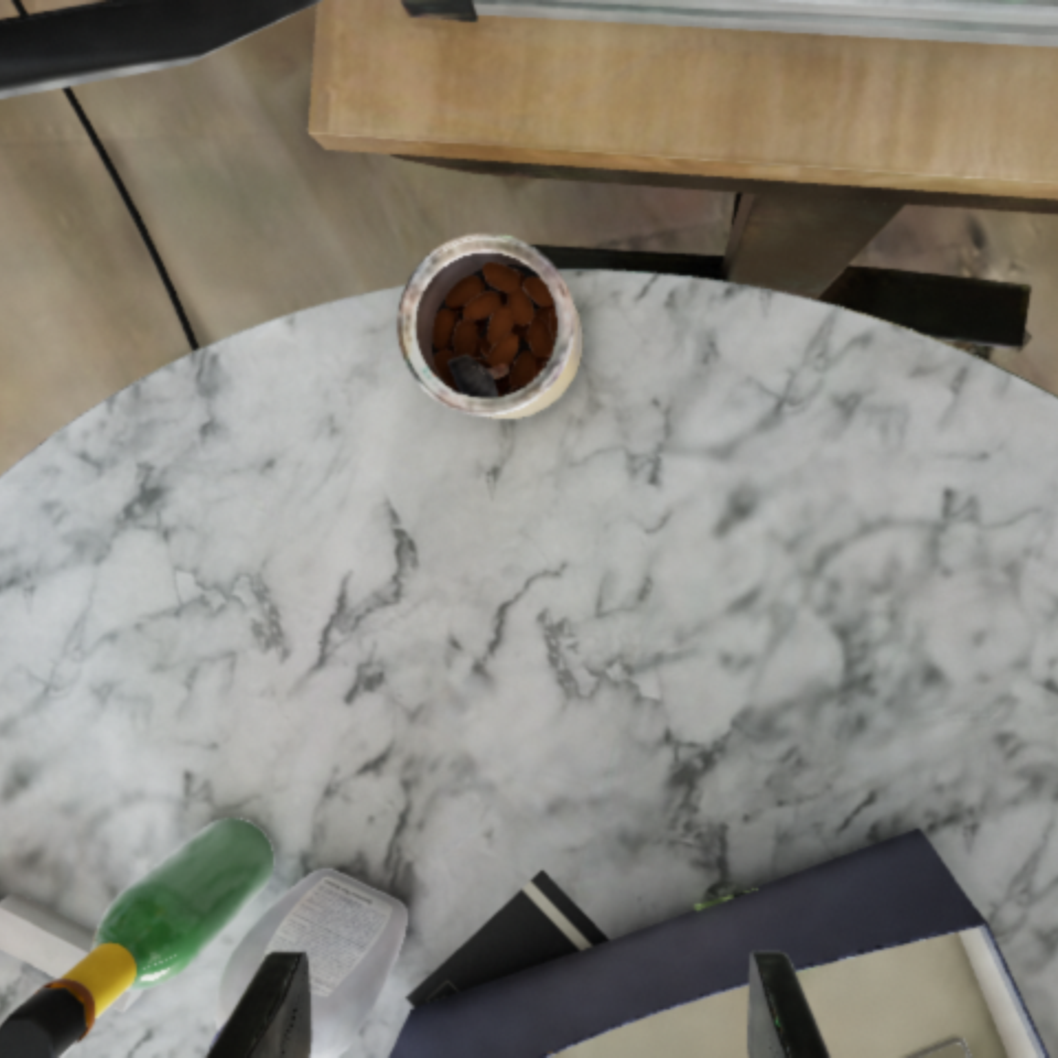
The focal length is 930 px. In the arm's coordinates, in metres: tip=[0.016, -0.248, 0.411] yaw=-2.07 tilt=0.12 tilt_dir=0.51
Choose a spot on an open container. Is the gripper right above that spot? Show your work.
Open container: at (527, 333)
Going straight down, the gripper lands at: (619, 644)
Offset right in the picture ~ -0.049 m
Offset up in the picture ~ 0.167 m
Picture right, in the arm's axes = (cos(yaw), sin(yaw)) = (cos(-2.07), sin(-2.07)) = (-0.479, -0.878)
Picture up, in the arm's axes = (-sin(yaw), cos(yaw)) = (0.878, -0.479)
Move = offset right * picture right + offset up * picture up = -0.049 * (-0.479, -0.878) + 0.167 * (0.878, -0.479) = (0.170, -0.037) m
Target = tip + move = (0.016, -0.248) + (0.170, -0.037) = (0.186, -0.285) m
Length of the move = sqrt(0.170**2 + (-0.037)**2) = 0.174 m
Lined up (within 0.02 m)? 0.174 >= 0.02, so no
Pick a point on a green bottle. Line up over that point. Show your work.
Green bottle: at (133, 951)
Going straight down, the gripper lands at: (619, 644)
Offset right in the picture ~ -0.212 m
Offset up in the picture ~ -0.120 m
Picture right, in the arm's axes = (cos(yaw), sin(yaw)) = (cos(-2.07), sin(-2.07)) = (-0.479, -0.878)
Picture up, in the arm's axes = (-sin(yaw), cos(yaw)) = (0.878, -0.479)
Move = offset right * picture right + offset up * picture up = -0.212 * (-0.479, -0.878) + (-0.120) * (0.878, -0.479) = (-0.004, 0.244) m
Target = tip + move = (0.016, -0.248) + (-0.004, 0.244) = (0.012, -0.004) m
Length of the move = sqrt((-0.004)**2 + 0.244**2) = 0.244 m
Lined up before the move (within 0.02 m)? 0.244 >= 0.02, so no
